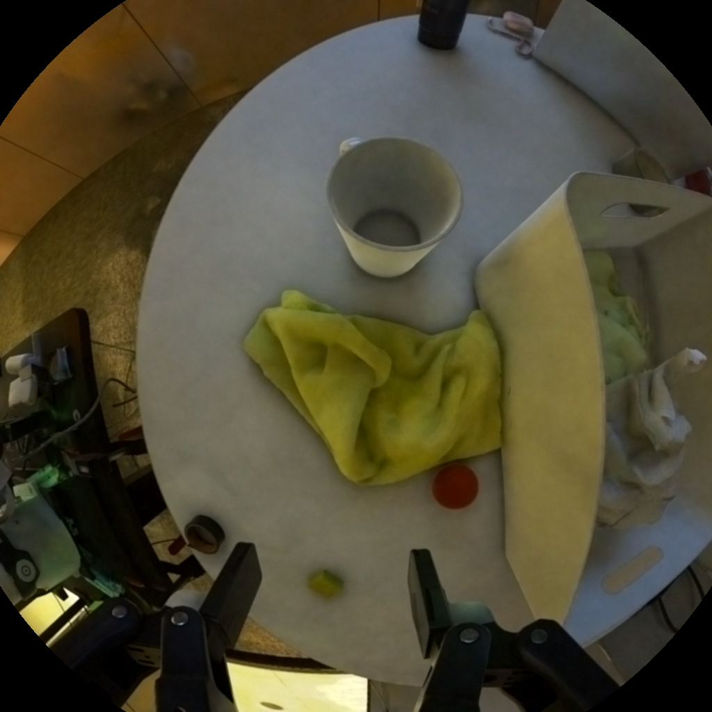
Q1. What's the length of the vector from the white cup located at (x=386, y=220) to the small white gadget located at (x=30, y=378)?
A) 342 mm B) 491 mm
A1. B

Q2. Judge whether the small white gadget located at (x=30, y=378) lies more than 130 mm away from the camera.
A) Yes B) No
A2. A

Q3. Need depth of the spot at pixel (x=230, y=135) from the camera.
A) 254 mm B) 1156 mm C) 542 mm D) 2464 mm
A3. A

Q4. Camera-to-yellow cloth located at (x=370, y=393) range?
A) 118 mm B) 231 mm C) 60 mm
A4. B

Q5. Compute the norm of the vector from the small dark ring located at (x=214, y=532) to the yellow cloth located at (x=370, y=393).
A) 247 mm B) 412 mm
A5. A

